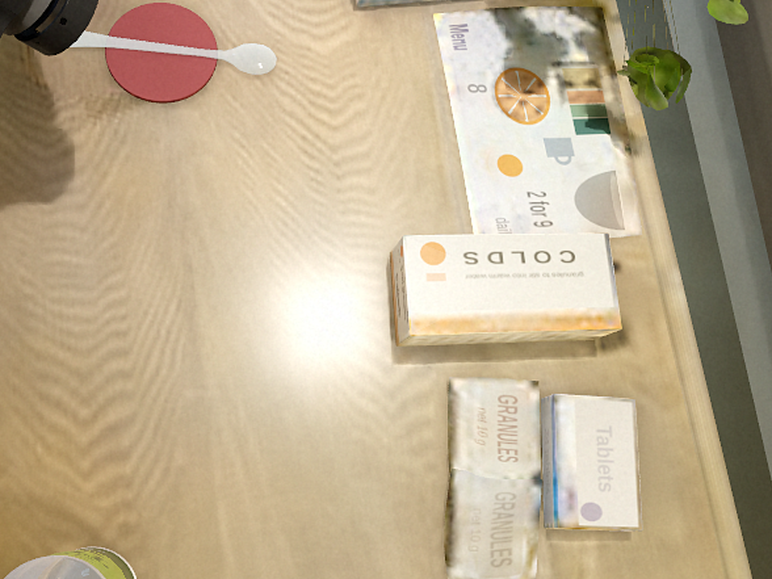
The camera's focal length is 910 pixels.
> For my lab report, what is the width of the white box at pixel (563, 297) (centimeters)? Answer in a sentence.
That'd be about 8.3 centimeters.
> please estimate depth for the red round coaster at pixel (162, 78)
Use centimeters. Tell me briefly.
72.3 centimeters, roughly.
> How far is the silvery sachet at pixel (489, 428) from me, looking through this camera (centimeters)? Answer in a sentence.
The silvery sachet at pixel (489, 428) sits about 68.5 centimeters away.
> what is distance of the white box at pixel (563, 297) to the camera
Use centimeters. Tell me briefly.
Somewhere near 67.2 centimeters.
> In the real world, how long is the white box at pixel (563, 297) (centimeters)? Answer in a sentence.
That's around 16.7 centimeters.
> Looking at the silvery sachet at pixel (489, 428), how wide is it (centimeters)? Tell me briefly.
Around 7.1 centimeters across.
